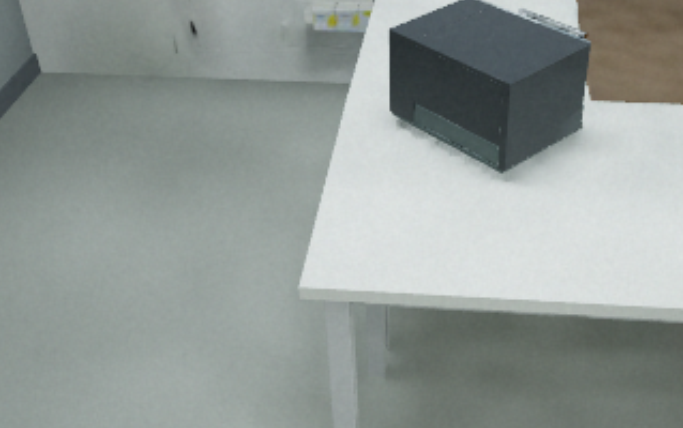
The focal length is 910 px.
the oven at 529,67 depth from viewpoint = 1.50 meters.
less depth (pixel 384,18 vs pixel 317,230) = Pixel 317,230.
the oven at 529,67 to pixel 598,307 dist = 0.43 meters.
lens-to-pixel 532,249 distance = 1.42 meters.
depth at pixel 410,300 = 1.36 meters.
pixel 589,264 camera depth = 1.38 meters.
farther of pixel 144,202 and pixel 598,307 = Pixel 144,202.
